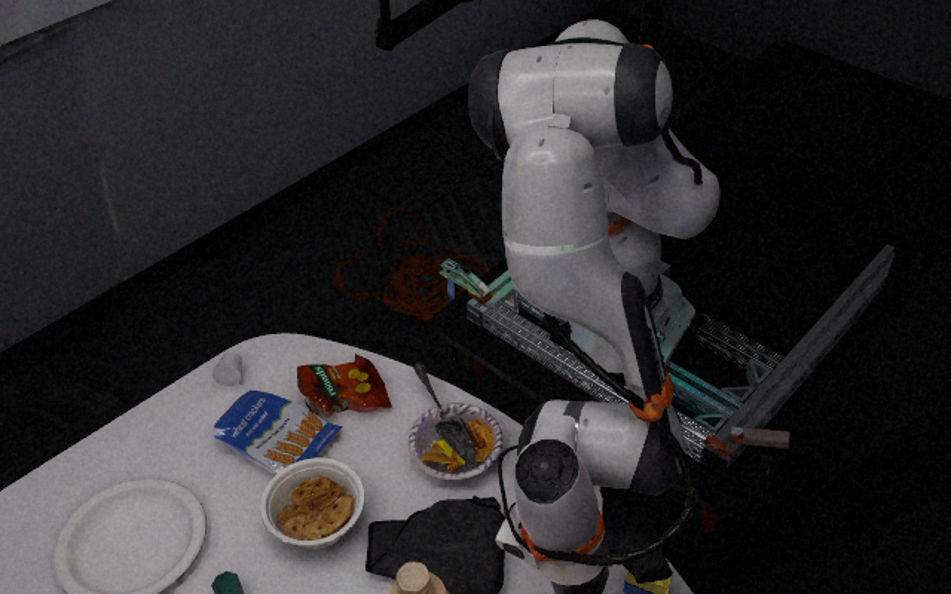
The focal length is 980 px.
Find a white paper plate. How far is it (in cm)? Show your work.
Location: (100, 542)
Opposite edges: (59, 536), (206, 536)
Span in the image = 206 - 59 = 147 px
Physical span ≈ 22.5 cm
Depth = focal length × physical span / span in the image = 980 × 22.5 / 147 = 150.0 cm
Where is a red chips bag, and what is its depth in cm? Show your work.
Location: (342, 395)
Opposite edges: (303, 395), (381, 379)
Span in the image = √((381 - 303)² + (395 - 379)²) = 80 px
Physical span ≈ 14.2 cm
Depth = focal length × physical span / span in the image = 980 × 14.2 / 80 = 173.9 cm
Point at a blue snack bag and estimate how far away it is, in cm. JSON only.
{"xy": [274, 422], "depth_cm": 162.6}
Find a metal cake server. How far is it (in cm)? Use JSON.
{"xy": [459, 447], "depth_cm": 156.2}
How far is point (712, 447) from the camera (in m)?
1.435
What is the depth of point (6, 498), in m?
1.555
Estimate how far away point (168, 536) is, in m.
1.496
